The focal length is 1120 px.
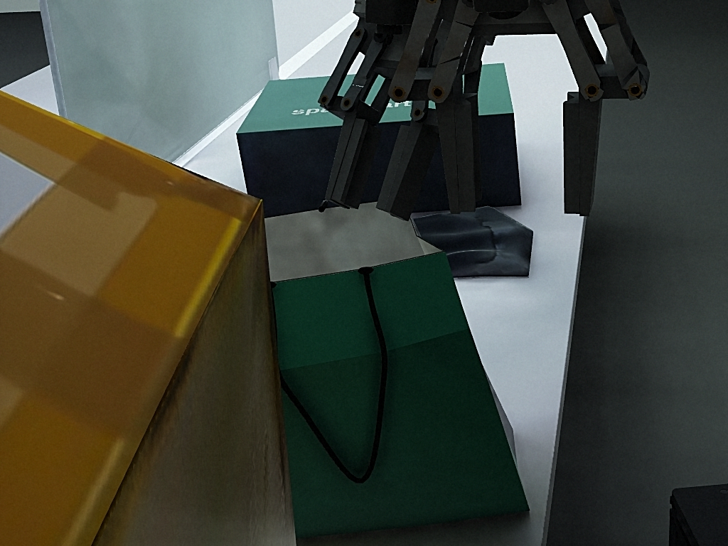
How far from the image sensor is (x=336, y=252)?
0.79 metres

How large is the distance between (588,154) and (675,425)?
6.047ft

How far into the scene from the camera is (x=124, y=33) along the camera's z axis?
4.785 ft

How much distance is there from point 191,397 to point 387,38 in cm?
38.9

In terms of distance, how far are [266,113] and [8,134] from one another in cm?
94.1

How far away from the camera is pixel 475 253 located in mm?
1209

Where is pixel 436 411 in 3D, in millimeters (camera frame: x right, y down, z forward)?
(46, 87, 707)

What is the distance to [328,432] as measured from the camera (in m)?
0.70

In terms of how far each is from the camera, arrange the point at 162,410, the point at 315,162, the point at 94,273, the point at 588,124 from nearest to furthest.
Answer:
the point at 162,410 < the point at 94,273 < the point at 588,124 < the point at 315,162

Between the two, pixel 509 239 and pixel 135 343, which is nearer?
pixel 135 343

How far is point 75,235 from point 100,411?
10.6 centimetres

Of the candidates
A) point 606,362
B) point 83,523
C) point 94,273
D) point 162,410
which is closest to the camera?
point 83,523

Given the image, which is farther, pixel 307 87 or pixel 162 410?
pixel 307 87

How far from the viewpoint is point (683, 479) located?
6.849 feet

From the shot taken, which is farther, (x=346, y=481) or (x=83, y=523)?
(x=346, y=481)

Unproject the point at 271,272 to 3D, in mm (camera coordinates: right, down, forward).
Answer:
(-65, 0, 785)

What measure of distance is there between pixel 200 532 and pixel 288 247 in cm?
38.9

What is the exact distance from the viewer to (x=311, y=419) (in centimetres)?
67.6

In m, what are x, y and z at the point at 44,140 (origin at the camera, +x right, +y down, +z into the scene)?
(-0.139, -0.058, 0.488)

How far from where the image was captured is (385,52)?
728 millimetres

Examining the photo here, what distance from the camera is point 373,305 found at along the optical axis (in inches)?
25.97

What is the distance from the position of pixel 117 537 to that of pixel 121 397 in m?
0.05

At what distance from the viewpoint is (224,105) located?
179.8 cm
